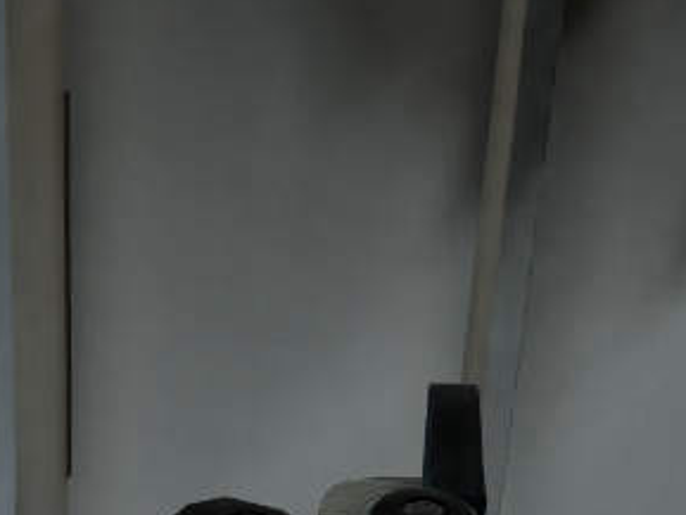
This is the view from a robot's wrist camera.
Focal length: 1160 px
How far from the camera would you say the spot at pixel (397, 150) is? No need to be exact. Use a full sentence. From where the picture was taken, the spot at pixel (397, 150) is about 22 centimeters away.
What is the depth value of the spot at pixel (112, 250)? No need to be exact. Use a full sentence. The distance between the lens and the spot at pixel (112, 250) is 23 centimeters.
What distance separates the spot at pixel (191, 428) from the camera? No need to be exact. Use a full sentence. The estimated depth of the spot at pixel (191, 428) from the camera is 24 centimeters.
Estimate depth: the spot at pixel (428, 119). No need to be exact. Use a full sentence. By my estimate, the spot at pixel (428, 119) is 22 centimeters from the camera.
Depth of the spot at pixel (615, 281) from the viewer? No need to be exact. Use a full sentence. From the lens, the spot at pixel (615, 281) is about 22 centimeters away.
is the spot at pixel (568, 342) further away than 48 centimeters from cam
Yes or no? No.
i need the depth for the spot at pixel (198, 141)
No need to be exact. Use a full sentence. Looking through the camera, the spot at pixel (198, 141) is about 22 centimeters away.
